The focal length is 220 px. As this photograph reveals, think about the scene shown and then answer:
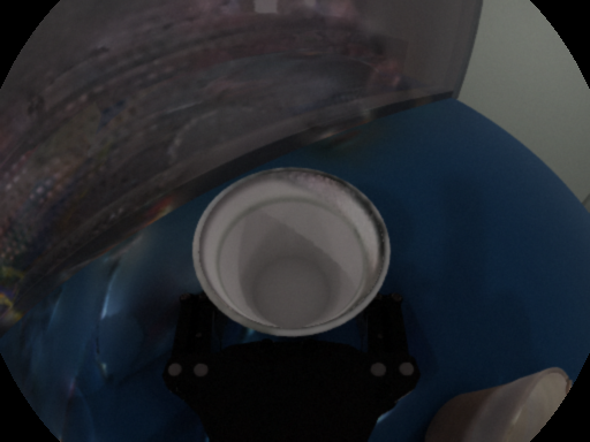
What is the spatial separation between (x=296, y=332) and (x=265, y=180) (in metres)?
0.074

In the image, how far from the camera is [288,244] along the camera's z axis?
0.144m

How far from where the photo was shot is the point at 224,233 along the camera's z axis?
10.4cm

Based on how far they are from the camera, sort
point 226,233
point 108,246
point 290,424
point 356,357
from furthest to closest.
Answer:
point 108,246, point 226,233, point 356,357, point 290,424

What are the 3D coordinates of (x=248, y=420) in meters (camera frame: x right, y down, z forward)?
(-0.014, 0.058, 0.046)

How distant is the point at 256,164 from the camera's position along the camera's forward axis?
0.219m

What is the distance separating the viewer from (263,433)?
4.2 cm

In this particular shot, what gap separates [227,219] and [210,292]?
4.4cm

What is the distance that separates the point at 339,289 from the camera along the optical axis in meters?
0.120

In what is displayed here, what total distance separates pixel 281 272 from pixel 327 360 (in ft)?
0.269

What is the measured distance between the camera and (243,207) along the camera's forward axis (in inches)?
4.38

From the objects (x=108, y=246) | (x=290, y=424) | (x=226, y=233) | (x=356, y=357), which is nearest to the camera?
(x=290, y=424)

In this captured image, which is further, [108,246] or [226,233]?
[108,246]

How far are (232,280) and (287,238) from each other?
0.047 m

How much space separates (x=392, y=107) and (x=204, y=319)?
0.370 metres

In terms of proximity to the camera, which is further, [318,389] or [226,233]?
[226,233]

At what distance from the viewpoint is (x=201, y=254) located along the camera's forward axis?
81mm

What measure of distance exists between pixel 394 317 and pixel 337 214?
5.9 cm

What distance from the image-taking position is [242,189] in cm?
10.5

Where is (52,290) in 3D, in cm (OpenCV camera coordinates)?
(-25.2, 7.3, 12.3)

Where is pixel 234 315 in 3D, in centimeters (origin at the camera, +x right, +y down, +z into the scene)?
(-1.9, 3.0, 6.4)

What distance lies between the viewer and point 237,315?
0.211ft

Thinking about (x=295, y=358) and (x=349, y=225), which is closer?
(x=295, y=358)
